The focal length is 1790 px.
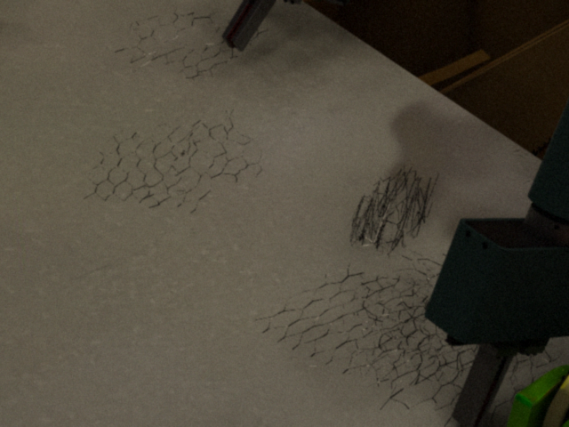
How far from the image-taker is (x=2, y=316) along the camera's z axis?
140.9 cm

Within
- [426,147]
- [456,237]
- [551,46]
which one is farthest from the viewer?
[551,46]

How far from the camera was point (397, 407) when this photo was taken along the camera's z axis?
51.93 inches

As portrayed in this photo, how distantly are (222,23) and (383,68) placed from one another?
0.572 feet

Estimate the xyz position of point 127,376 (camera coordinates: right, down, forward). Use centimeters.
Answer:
(-11.8, 12.3, 135.2)

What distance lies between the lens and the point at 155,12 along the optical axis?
1758mm

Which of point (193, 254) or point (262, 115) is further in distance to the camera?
point (262, 115)

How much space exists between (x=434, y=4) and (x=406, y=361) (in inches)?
54.08

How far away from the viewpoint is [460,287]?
120.5 cm

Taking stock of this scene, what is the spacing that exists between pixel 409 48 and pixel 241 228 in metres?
1.224

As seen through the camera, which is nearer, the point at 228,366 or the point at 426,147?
the point at 228,366

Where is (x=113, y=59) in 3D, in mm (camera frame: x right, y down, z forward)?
(-162, -146, 1694)

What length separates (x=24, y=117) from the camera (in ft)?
5.321

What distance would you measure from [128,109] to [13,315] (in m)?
0.288

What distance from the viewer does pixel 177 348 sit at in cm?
137.5

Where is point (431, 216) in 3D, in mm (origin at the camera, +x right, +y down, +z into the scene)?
(123, 3, 1496)

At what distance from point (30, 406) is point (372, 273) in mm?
298

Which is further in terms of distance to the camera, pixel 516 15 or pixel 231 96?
pixel 516 15

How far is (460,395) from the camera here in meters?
1.292

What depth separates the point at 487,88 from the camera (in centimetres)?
239.5

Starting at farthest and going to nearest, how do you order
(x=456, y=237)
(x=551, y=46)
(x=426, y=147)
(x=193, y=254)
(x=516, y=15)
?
(x=516, y=15) > (x=551, y=46) > (x=426, y=147) > (x=193, y=254) > (x=456, y=237)

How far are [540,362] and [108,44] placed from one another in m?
0.581

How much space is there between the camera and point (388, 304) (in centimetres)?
141.0
